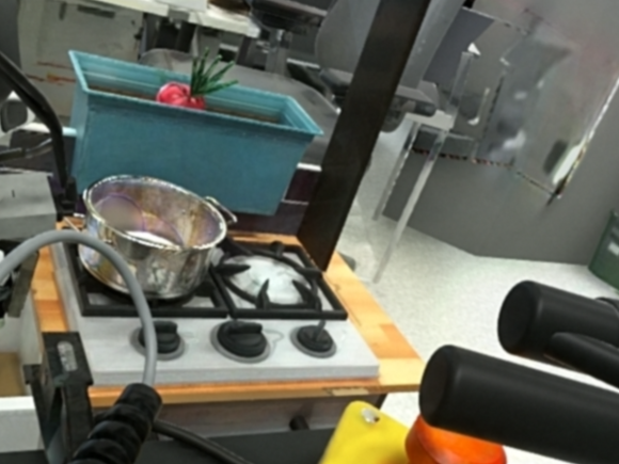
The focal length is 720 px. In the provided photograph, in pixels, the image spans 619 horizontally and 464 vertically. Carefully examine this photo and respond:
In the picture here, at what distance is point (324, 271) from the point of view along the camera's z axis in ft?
2.890

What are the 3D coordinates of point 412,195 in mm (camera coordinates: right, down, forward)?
(290, -101, 2015)

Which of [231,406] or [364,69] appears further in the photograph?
[364,69]

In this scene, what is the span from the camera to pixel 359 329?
79.5 cm

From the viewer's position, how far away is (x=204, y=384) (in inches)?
24.84

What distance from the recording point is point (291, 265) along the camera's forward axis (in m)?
0.831

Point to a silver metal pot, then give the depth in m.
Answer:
(160, 216), 0.732 m

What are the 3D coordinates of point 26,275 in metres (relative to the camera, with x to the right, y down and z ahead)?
(-0.213, 0.033, 0.545)

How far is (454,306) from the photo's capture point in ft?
7.168

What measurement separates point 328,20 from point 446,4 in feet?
1.496

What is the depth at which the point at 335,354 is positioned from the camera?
0.710 meters

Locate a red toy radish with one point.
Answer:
(180, 93)

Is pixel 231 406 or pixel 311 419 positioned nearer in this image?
pixel 231 406

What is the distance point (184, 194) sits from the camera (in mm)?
719

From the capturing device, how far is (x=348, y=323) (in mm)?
768

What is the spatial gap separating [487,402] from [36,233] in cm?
33.8

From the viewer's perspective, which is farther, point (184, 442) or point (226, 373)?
point (226, 373)

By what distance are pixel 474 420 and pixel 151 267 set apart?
472mm

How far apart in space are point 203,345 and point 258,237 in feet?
0.874
